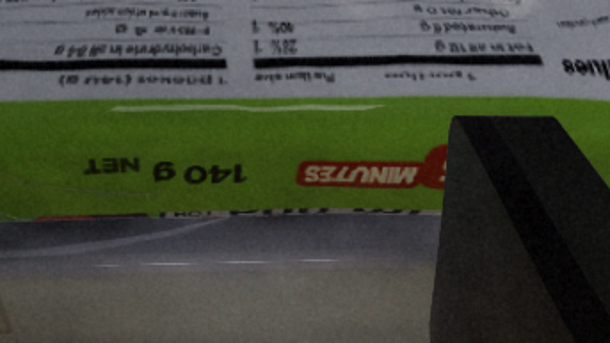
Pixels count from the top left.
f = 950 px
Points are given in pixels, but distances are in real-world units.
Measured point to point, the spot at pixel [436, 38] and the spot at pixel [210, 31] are 0.04 m apart.
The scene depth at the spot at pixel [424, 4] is 0.16 m.
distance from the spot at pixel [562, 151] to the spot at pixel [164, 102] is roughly 0.09 m
